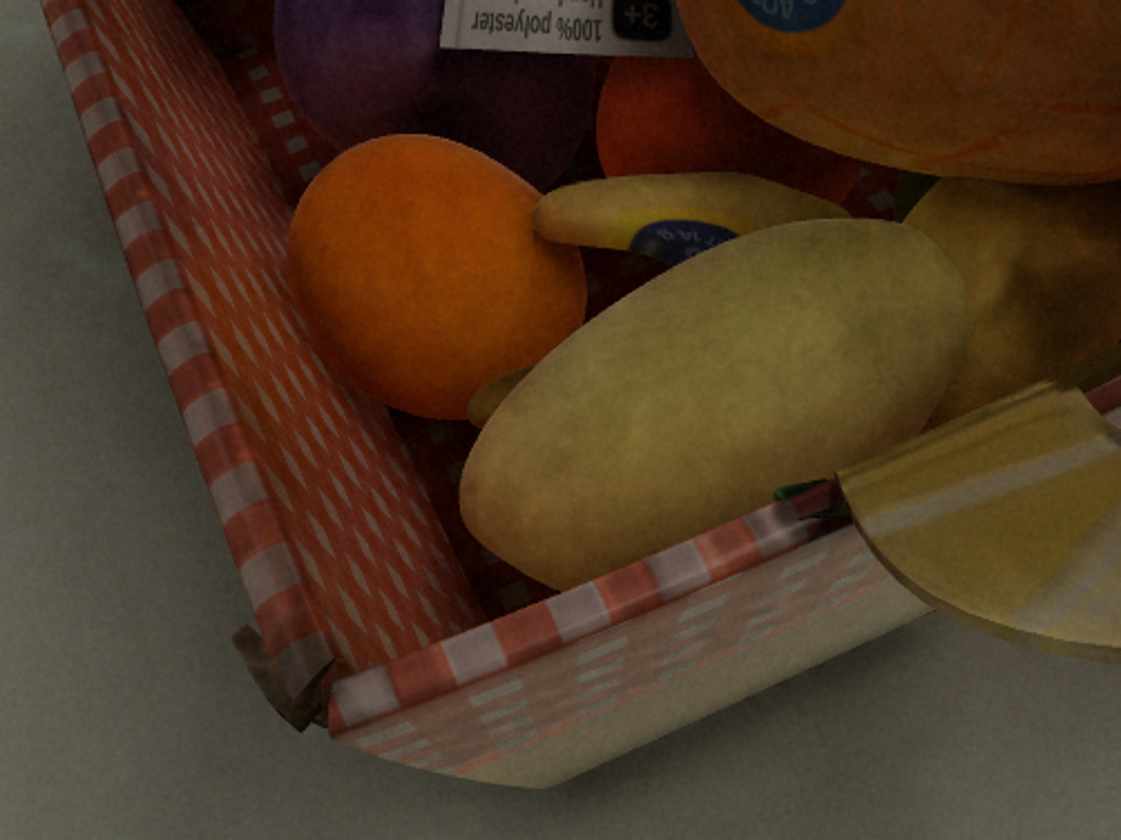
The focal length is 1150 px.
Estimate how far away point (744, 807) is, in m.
0.19
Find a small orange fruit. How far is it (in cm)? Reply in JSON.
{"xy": [414, 307], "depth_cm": 18.9}
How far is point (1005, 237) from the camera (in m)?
0.15
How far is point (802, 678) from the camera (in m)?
0.20
